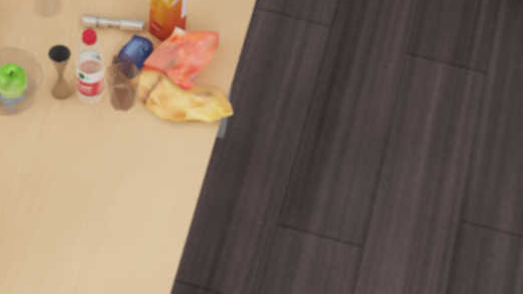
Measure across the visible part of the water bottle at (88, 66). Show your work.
Actual span ≈ 6.5 cm
Endpoints: (75, 66), (104, 66)
Span in the image = 104 − 75 = 29 px
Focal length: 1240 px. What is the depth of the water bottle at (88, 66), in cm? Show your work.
Depth = focal length × actual span / span in the image = 1240 × 6.5 / 29 = 277.9 cm
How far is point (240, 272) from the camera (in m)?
3.421
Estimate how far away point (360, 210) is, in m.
3.555
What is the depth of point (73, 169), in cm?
275.1
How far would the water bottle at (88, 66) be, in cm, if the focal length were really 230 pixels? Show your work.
Depth = focal length × actual span / span in the image = 230 × 6.5 / 29 = 51.6 cm
